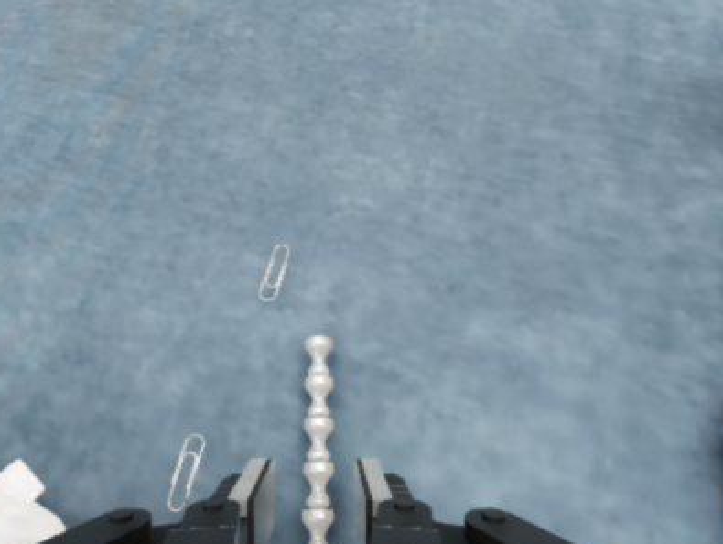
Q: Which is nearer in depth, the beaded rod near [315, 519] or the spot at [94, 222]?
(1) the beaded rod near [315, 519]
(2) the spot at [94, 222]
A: (1) the beaded rod near [315, 519]
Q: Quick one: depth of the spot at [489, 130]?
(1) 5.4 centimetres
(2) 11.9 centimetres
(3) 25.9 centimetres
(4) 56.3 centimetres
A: (3) 25.9 centimetres
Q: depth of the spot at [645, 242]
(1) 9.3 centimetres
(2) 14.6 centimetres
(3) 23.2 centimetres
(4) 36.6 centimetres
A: (3) 23.2 centimetres
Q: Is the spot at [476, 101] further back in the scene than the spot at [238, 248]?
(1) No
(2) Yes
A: (2) Yes
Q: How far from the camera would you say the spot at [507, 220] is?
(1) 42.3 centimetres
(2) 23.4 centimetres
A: (2) 23.4 centimetres
